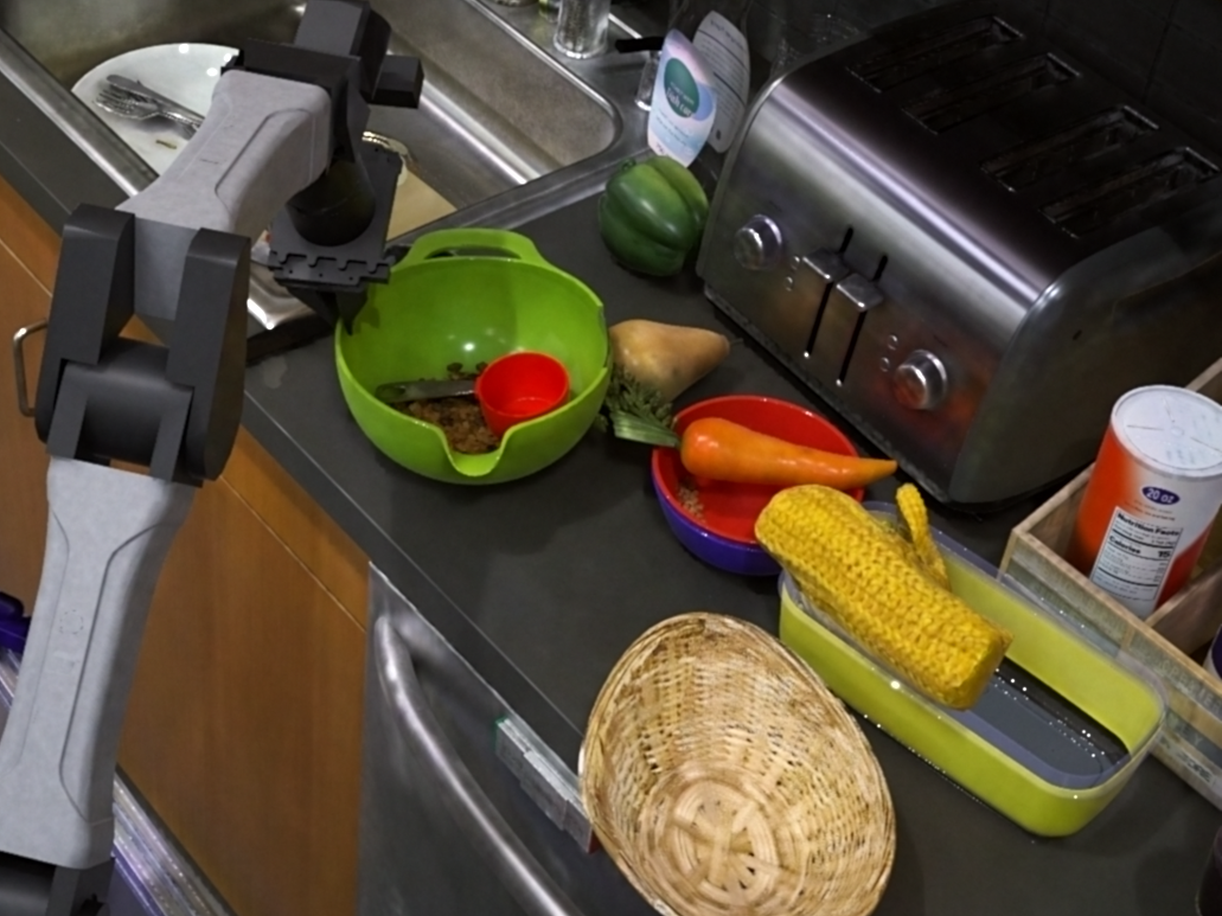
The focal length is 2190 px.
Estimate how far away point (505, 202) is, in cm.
172.7
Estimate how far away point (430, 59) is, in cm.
202.5
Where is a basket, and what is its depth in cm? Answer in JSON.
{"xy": [778, 809], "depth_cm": 129.6}
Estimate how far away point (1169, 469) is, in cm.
127.0
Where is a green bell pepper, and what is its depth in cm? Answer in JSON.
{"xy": [665, 213], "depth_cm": 161.5}
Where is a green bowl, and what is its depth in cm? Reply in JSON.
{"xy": [501, 306], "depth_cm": 155.7}
